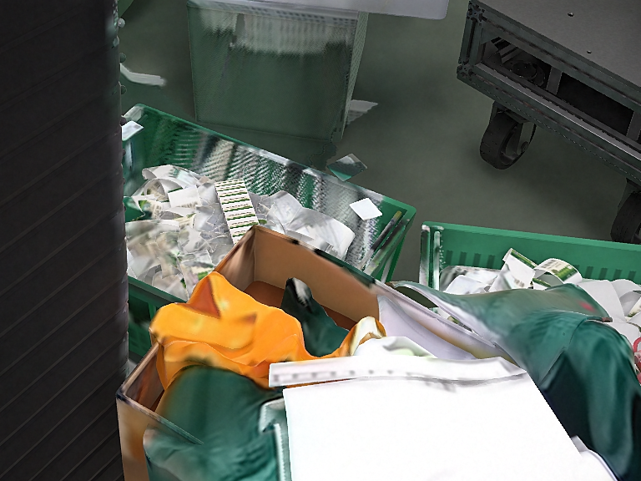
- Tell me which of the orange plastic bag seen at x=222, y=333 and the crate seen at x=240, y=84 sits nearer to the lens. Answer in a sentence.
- Between the orange plastic bag seen at x=222, y=333 and the crate seen at x=240, y=84, the one closer to the camera is the orange plastic bag.
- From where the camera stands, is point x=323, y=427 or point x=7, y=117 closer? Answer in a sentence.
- Between point x=323, y=427 and point x=7, y=117, the one more in the foreground is point x=7, y=117.
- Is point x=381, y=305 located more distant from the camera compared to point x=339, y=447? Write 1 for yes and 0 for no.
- 1
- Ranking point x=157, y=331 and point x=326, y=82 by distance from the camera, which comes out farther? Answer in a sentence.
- Of point x=157, y=331 and point x=326, y=82, the one with the larger depth is point x=326, y=82.
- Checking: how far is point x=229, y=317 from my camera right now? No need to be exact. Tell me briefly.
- The distance between the lens and point x=229, y=317 is 125 cm.
